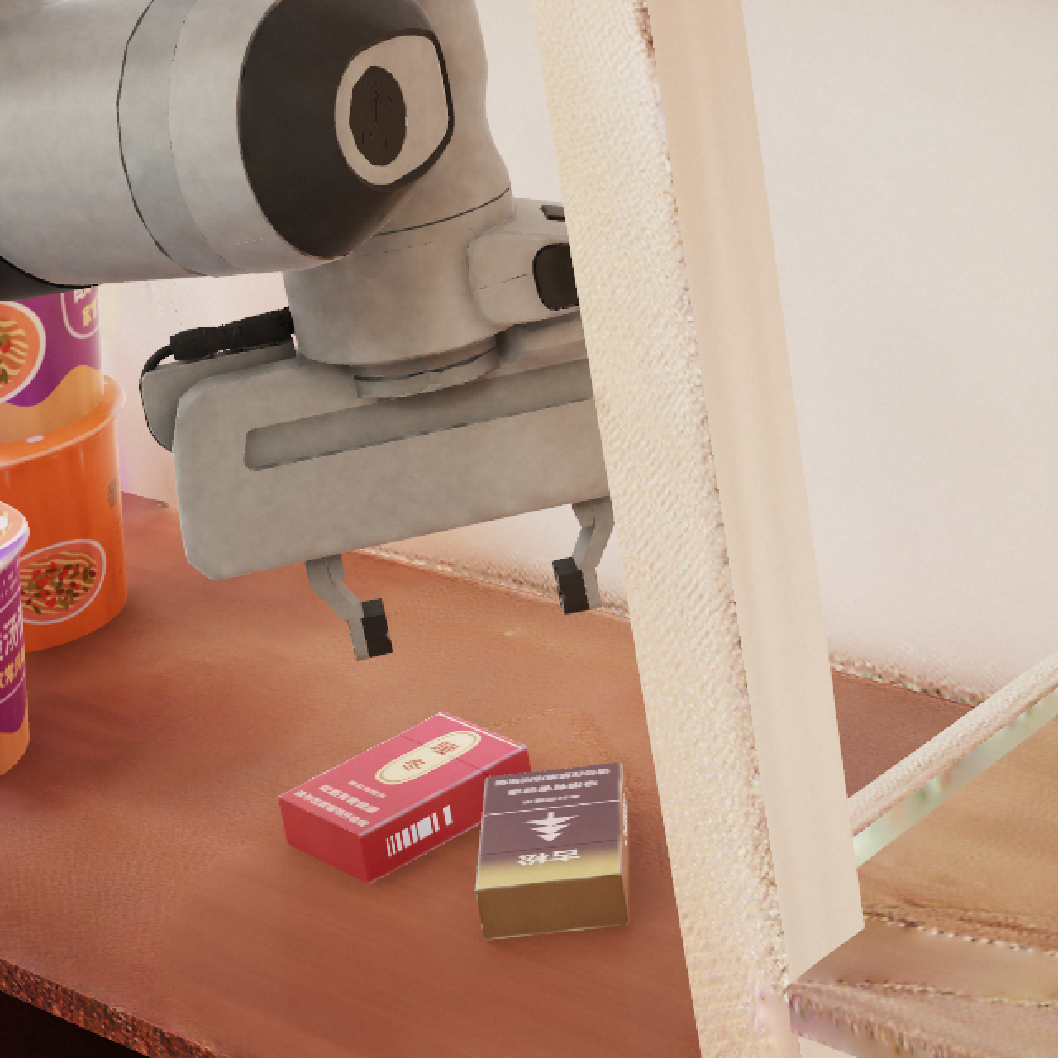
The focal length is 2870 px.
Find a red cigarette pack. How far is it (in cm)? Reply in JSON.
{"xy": [433, 761], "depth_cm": 117.7}
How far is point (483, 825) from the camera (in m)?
1.121
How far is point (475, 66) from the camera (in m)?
1.006
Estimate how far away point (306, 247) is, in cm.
92.4
